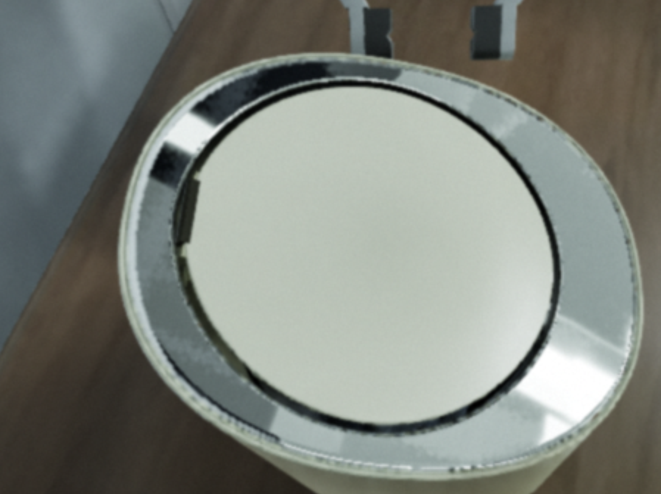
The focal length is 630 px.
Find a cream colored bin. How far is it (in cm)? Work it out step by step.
Pixel: (321, 177)
Endpoints: (159, 124), (603, 420)
Apparent span = √((603 - 159)² + (420 - 124)²) = 534 px
True span ≈ 14.3 cm
Depth = focal length · true span / apparent span = 630 · 14.3 / 534 = 16.9 cm
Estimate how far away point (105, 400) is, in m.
0.296
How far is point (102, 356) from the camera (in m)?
0.304
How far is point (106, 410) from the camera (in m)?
0.294
